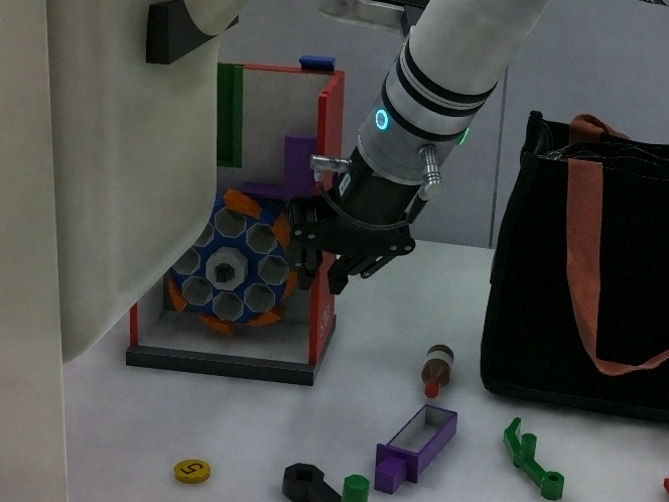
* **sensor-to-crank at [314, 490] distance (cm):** 80.2
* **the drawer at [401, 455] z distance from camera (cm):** 83.6
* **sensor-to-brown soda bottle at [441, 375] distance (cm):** 95.7
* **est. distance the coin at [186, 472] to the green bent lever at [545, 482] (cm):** 23.7
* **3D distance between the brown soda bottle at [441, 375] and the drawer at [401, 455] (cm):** 13.3
